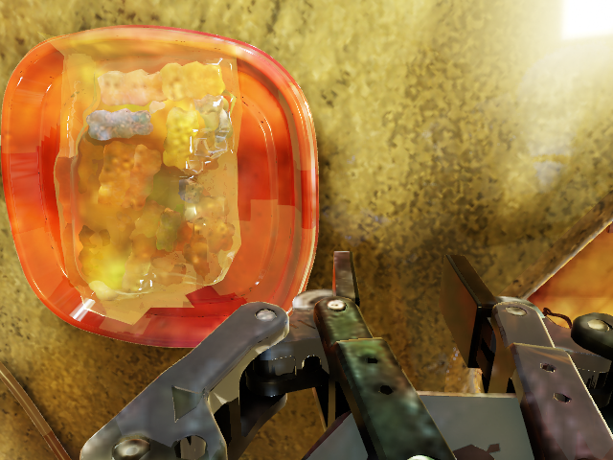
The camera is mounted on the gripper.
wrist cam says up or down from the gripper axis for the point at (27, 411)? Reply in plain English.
In the camera picture, the vertical way to aim at the point at (27, 411) is down.
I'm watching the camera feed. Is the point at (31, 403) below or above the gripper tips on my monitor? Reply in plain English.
In the picture, the point at (31, 403) is below the gripper tips.
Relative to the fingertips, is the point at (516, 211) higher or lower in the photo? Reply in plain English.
The point at (516, 211) is higher in the photo.
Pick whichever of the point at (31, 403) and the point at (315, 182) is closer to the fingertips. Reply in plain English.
From the fingertips, the nearer of the point at (31, 403) and the point at (315, 182) is the point at (315, 182).
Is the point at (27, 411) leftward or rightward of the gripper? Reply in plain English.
For alignment with the point at (27, 411), the direction of travel is left.
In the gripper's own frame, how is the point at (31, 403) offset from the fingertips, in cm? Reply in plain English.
In the end effector's frame, the offset from the fingertips to the point at (31, 403) is 20.1 cm left, 12.3 cm down and 7.2 cm forward.
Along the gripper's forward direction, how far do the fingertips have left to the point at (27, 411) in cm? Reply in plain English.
The axial distance from the jaws to the point at (27, 411) is 6.9 cm.
